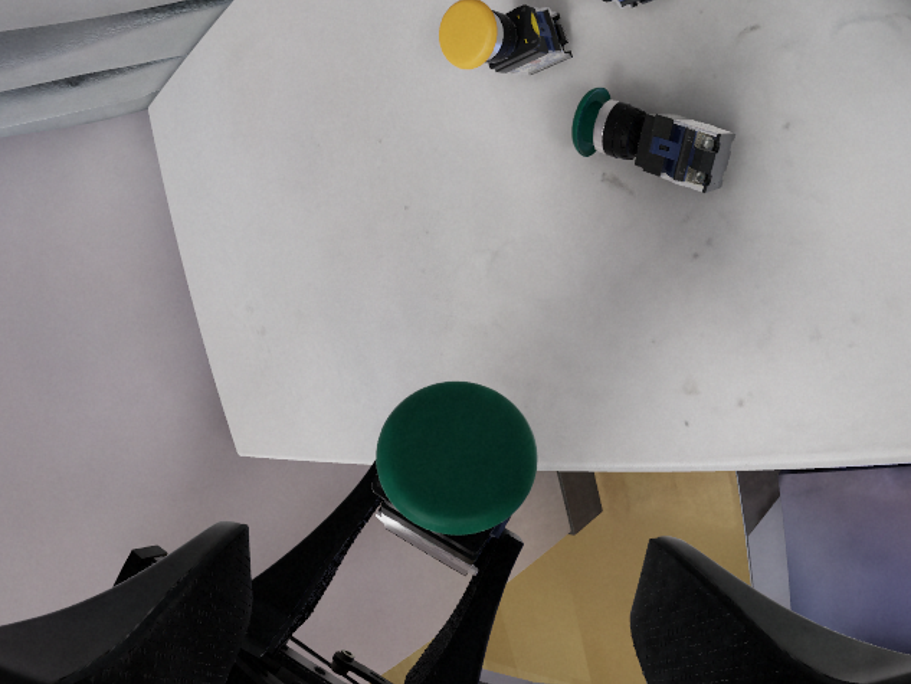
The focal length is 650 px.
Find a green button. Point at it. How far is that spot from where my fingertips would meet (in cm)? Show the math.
Where the fingertips would meet: at (452, 571), depth: about 11.7 cm
Green button: at (445, 473), depth: about 14.6 cm
Ahead = object depth - fingertip depth = 14.6 - 11.7 = 2.9 cm
Right of the fingertips: about 0.0 cm
Down from the fingertips: about -1.3 cm
Straight-line distance = sqrt(ahead^2 + right^2 + down^2) = sqrt(2.9^2 + 0.0^2 + (-1.3)^2) = 3.2 cm
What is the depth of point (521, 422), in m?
0.153
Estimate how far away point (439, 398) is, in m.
0.155
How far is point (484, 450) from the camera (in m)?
0.149
